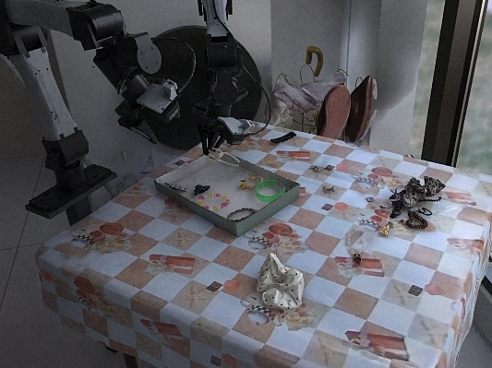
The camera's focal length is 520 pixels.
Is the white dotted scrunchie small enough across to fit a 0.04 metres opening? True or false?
false
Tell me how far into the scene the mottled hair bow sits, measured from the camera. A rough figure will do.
1.2 metres
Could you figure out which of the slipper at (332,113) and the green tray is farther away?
the slipper
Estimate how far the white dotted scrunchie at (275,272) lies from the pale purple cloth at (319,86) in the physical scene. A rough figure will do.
1.1 metres
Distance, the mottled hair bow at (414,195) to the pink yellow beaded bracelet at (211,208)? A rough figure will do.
0.5 metres
